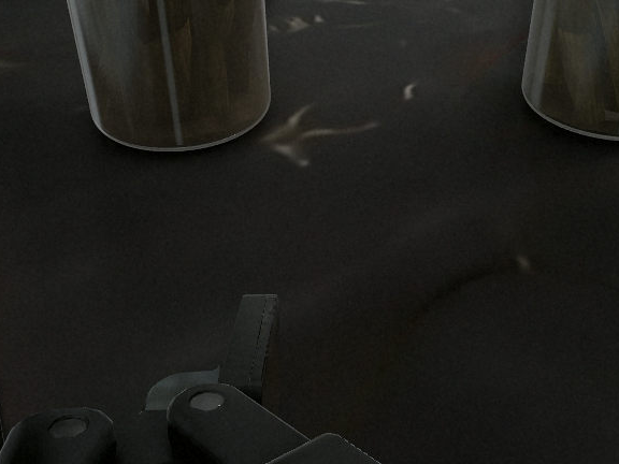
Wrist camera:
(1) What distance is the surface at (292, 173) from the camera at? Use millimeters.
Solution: 315 mm
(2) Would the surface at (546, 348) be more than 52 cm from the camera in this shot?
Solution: No
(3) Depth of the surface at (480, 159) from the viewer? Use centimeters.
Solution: 32.0 cm
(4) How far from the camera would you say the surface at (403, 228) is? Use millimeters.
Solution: 283 mm
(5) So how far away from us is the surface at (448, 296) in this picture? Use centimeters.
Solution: 25.3 cm
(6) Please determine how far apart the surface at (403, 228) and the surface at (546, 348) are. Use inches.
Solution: 2.8 in
